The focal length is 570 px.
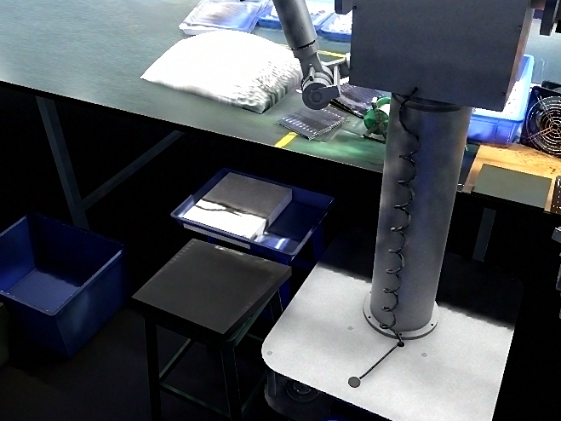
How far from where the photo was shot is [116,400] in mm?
1761

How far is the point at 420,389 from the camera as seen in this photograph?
1.283 metres

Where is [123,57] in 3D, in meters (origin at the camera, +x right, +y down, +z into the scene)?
(-0.577, -0.560, 2.067)

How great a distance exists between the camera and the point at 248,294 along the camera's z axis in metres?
1.415

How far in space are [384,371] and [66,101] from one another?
1284mm

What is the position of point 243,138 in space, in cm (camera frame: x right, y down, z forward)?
(-10.1, -19.9, 157.0)

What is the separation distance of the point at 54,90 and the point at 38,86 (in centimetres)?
7.3

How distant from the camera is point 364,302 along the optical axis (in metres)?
1.481

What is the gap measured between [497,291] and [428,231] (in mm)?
438

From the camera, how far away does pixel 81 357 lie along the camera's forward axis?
1.899 meters

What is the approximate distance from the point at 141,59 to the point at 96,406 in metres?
1.192

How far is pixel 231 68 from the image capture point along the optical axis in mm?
1756

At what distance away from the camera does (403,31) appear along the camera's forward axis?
3.208 feet

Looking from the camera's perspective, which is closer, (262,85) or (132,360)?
(262,85)

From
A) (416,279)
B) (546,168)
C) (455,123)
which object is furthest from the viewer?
(546,168)

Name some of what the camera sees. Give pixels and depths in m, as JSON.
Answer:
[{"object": "blue tray", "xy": [303, 215], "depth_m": 1.711}, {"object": "flat rectangular block", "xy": [258, 202], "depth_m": 1.701}, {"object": "blue crate", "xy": [23, 265], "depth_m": 2.193}]

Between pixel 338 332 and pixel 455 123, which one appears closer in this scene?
pixel 455 123

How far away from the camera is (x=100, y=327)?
6.570 ft
